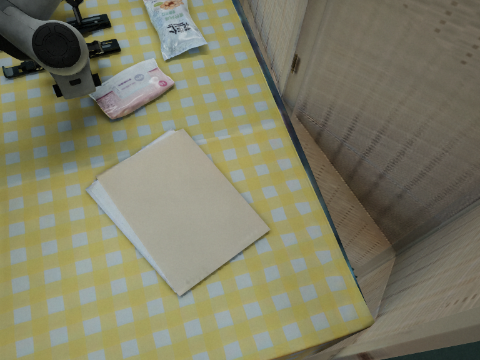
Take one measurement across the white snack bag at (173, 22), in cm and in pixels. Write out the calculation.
True size ≈ 9.3 cm
Endpoints: (155, 29), (191, 17)
Apparent size = sqrt((191 - 155)^2 + (29 - 17)^2) = 38 px
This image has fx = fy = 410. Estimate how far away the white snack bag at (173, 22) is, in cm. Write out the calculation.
Depth = focal length * true size / apparent size = 410 * 9.3 / 38 = 100.3 cm
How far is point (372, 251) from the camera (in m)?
1.32
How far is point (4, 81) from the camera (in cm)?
92.6
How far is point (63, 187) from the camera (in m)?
0.82
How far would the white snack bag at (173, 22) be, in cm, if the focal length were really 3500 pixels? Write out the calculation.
Depth = focal length * true size / apparent size = 3500 * 9.3 / 38 = 856.6 cm
